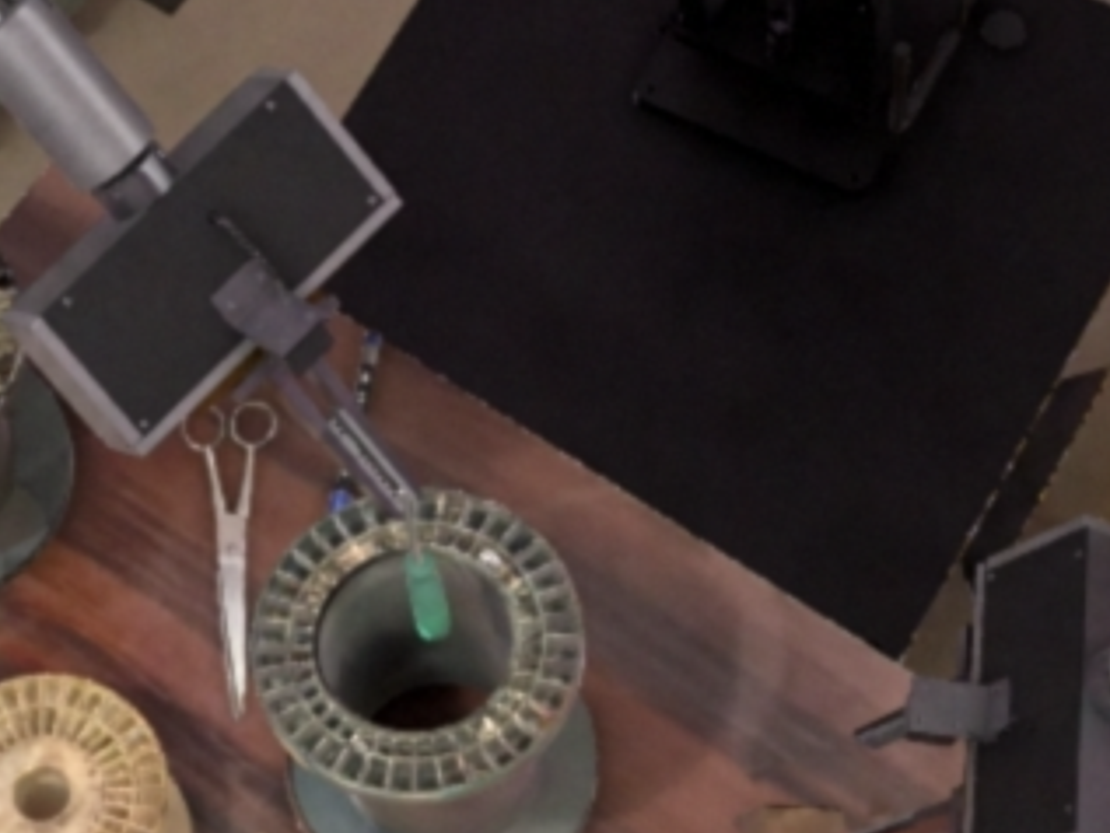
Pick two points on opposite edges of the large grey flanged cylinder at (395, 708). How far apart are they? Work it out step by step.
Real size ≈ 14.6 cm
Edge pixels: (273, 729), (580, 678)
Size in the image = sqrt((580 - 273)^2 + (729 - 678)^2) = 311 px
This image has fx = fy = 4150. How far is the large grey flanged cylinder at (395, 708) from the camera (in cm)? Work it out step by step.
Depth = focal length * real size / size in the image = 4150 * 14.6 / 311 = 194.8 cm
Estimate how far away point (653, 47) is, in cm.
275.4
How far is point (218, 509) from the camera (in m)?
2.182
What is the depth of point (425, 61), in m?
2.773
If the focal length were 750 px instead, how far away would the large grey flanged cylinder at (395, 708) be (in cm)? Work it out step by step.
Depth = focal length * real size / size in the image = 750 * 14.6 / 311 = 35.2 cm
